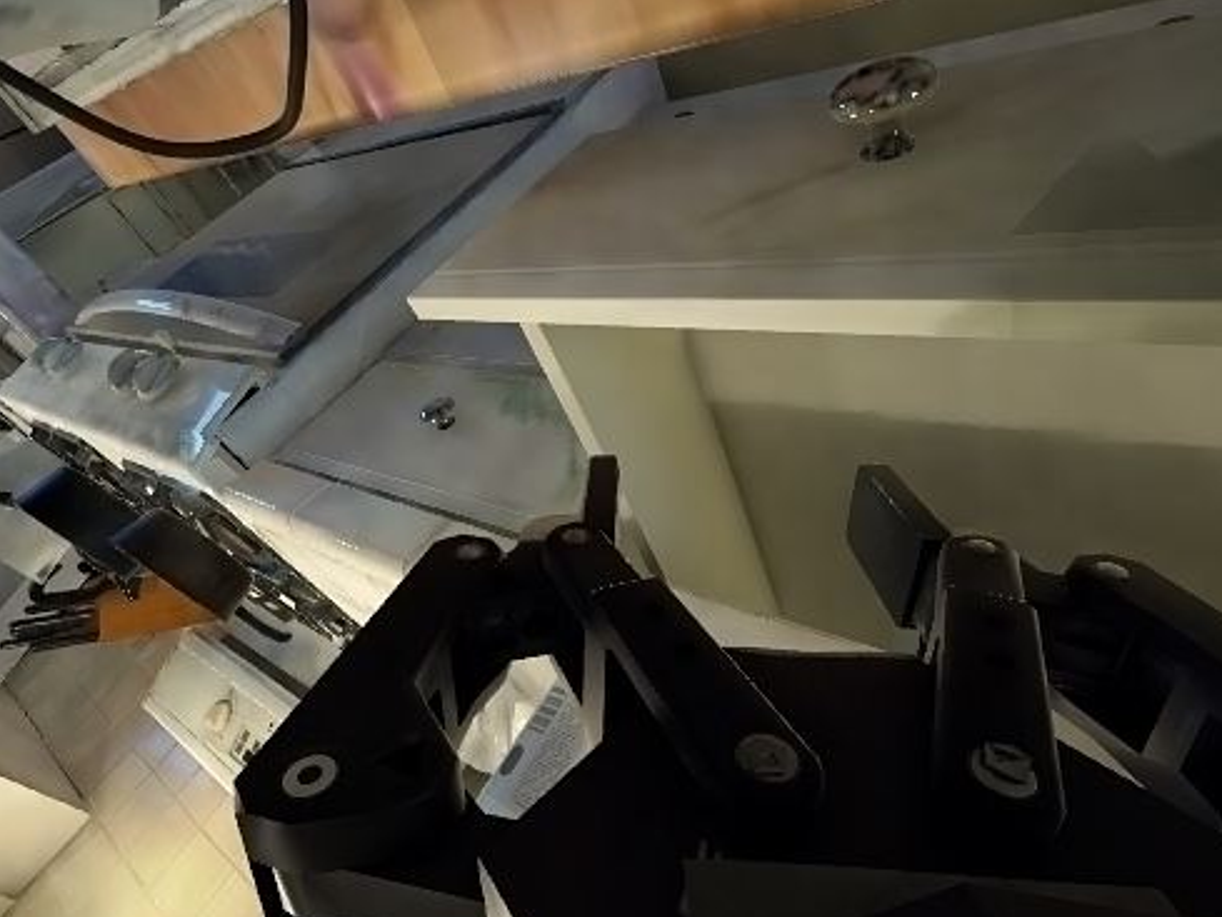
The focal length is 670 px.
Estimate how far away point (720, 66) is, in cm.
101.4
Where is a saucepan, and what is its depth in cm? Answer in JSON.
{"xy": [208, 580], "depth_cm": 72.0}
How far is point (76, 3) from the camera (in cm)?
25.5
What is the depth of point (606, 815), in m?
0.072
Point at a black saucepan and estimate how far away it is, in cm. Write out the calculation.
Pixel: (93, 525)
Edges: (52, 532), (84, 474)
Span in the image = √((84 − 52)² + (532 − 474)²) = 66 px
Actual span ≈ 9.1 cm
Distance from the camera = focal length × actual span / span in the image = 670 × 9.1 / 66 = 92.4 cm
